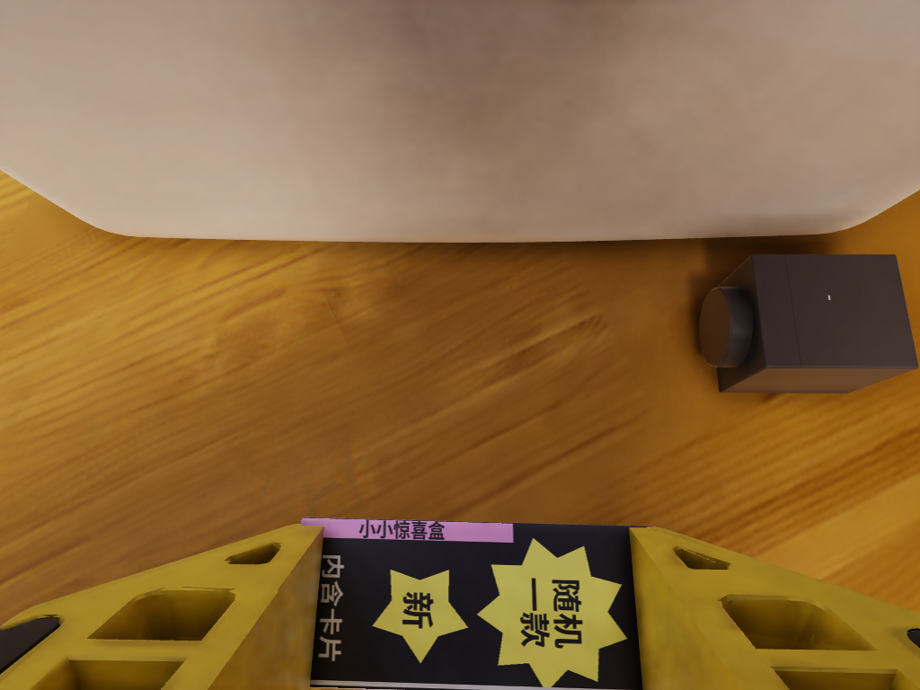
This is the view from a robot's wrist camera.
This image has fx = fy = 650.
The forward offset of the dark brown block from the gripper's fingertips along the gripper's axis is 78 mm.
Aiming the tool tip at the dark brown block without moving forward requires 91 mm to the right and 3 mm up.
